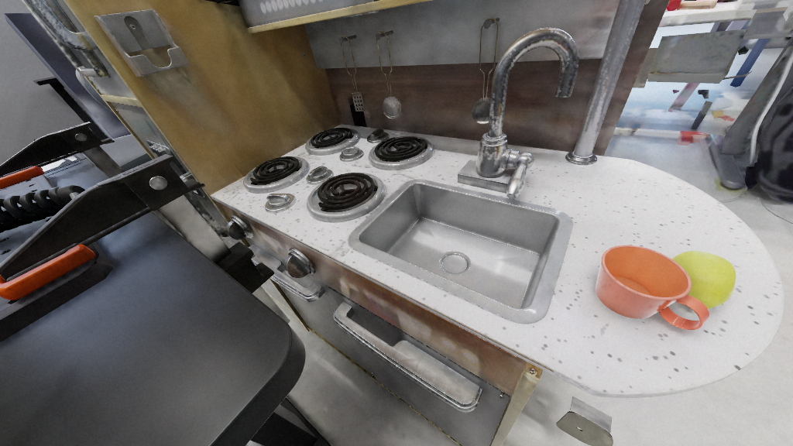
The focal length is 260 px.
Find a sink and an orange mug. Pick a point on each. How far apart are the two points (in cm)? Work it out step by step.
Sink: pixel (421, 217), depth ≈ 48.3 cm
Orange mug: pixel (630, 293), depth ≈ 20.9 cm
Gap across the image ≈ 15.6 cm
Depth gap = 48.3 - 20.9 = 27.4 cm
Total distance = √(gap across the image² + depth gap²) = √(15.6² + 27.4²) = 31.5 cm
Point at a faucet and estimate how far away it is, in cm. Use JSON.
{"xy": [568, 63], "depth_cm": 30.7}
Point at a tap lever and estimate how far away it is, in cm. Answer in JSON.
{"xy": [520, 176], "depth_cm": 35.5}
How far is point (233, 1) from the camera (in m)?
0.469
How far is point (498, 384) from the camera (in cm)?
28.3
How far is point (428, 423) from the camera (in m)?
0.648
